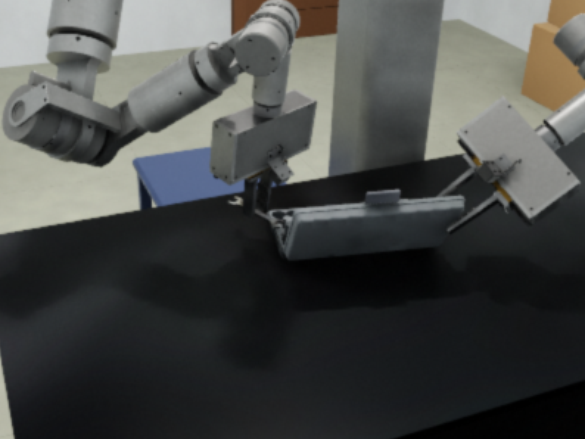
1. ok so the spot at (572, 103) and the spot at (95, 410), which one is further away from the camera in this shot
the spot at (572, 103)
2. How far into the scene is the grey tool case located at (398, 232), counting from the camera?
45.2 inches
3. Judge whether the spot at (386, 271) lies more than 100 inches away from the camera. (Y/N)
N
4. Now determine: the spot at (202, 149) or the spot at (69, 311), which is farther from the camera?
the spot at (202, 149)
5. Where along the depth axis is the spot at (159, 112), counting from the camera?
42.0 inches
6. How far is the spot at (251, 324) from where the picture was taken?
41.9 inches
